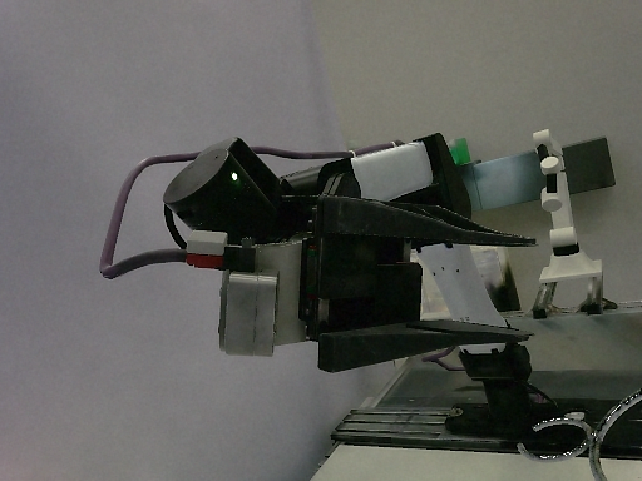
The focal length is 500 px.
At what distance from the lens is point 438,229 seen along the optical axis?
0.965ft

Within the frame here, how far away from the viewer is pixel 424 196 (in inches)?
24.40

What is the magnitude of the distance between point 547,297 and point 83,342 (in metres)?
1.08

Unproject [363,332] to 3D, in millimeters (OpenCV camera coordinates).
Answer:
(25, 54, 296)

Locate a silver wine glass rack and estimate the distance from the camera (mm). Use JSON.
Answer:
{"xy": [616, 411], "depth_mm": 330}

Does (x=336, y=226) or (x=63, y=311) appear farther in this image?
(x=63, y=311)

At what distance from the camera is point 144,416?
587 mm

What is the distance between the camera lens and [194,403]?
25.71 inches

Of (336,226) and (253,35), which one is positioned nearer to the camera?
(336,226)

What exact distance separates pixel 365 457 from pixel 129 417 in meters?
0.39

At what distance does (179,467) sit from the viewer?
2.029ft

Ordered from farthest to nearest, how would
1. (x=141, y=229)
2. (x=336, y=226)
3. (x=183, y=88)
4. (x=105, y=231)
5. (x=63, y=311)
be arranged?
(x=183, y=88)
(x=141, y=229)
(x=105, y=231)
(x=63, y=311)
(x=336, y=226)

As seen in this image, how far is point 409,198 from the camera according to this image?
2.076 ft

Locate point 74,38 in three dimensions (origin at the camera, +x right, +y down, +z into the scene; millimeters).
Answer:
(-285, -234, 581)

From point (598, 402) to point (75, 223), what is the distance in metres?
0.78

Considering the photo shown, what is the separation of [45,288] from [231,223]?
0.29m

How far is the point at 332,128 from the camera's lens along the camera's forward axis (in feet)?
3.53

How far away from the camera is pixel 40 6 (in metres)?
0.55
